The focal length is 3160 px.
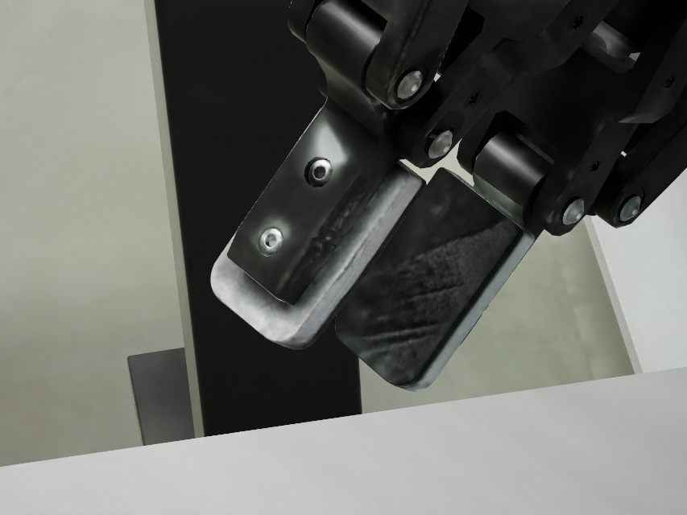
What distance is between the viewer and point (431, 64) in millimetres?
509

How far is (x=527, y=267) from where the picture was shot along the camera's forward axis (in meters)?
1.838

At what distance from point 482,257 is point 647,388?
0.070m

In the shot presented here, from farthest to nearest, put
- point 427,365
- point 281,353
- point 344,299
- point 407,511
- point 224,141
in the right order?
1. point 281,353
2. point 224,141
3. point 427,365
4. point 344,299
5. point 407,511

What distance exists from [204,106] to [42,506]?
61.5 centimetres

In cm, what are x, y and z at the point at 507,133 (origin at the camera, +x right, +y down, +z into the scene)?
(3.0, -2.3, 57.4)

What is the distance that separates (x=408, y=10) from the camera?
1.637ft

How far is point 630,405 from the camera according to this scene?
0.501 m

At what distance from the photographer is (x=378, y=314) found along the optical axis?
574 mm

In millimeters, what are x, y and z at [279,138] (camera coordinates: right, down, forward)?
(-23, -42, 1115)

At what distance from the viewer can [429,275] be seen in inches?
22.44

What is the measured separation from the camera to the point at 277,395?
3.956ft

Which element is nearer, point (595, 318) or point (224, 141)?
point (224, 141)

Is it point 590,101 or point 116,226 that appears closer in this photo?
point 590,101

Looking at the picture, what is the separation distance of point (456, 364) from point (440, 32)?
1.283 meters

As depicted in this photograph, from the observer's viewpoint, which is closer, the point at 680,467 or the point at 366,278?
the point at 680,467

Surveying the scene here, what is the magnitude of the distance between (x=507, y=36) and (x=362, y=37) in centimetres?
2.7

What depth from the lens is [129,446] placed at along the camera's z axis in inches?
68.83

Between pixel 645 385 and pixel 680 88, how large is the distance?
0.077 m

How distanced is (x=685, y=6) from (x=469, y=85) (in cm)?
4.9

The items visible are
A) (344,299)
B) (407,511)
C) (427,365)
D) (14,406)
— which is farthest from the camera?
(14,406)

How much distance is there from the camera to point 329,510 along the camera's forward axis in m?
0.487

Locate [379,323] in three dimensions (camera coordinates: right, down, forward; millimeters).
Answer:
(7, 12, 573)
